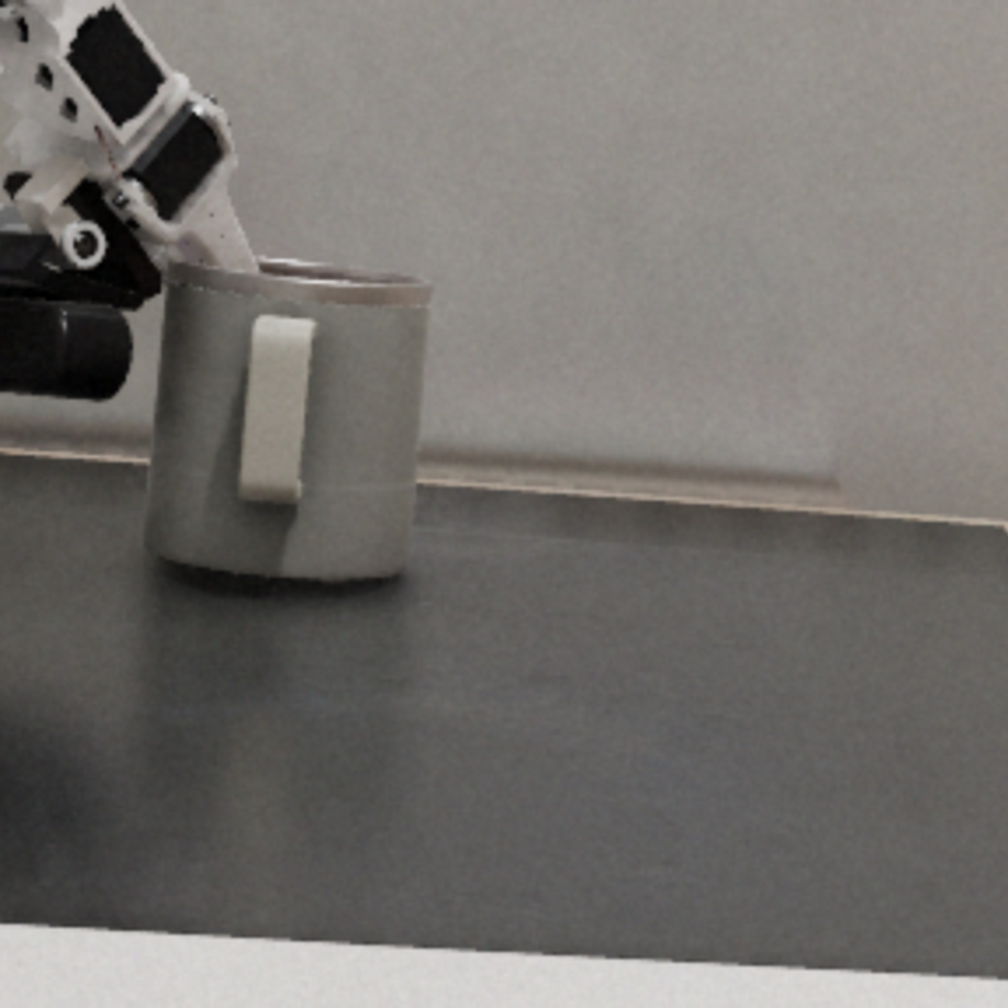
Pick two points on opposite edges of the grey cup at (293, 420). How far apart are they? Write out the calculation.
Real size ≈ 8.7 cm
Endpoints: (154, 407), (419, 432)
Apparent size = √((419 - 154)² + (432 - 407)²) = 266 px
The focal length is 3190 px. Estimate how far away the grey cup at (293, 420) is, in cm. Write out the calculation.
Distance = focal length · real size / apparent size = 3190 · 8.7 / 266 = 104.3 cm
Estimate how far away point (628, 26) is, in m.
1.263
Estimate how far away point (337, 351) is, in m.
1.031
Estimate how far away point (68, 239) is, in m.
1.014
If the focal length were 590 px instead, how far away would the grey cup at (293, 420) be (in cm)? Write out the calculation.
Distance = focal length · real size / apparent size = 590 · 8.7 / 266 = 19.3 cm
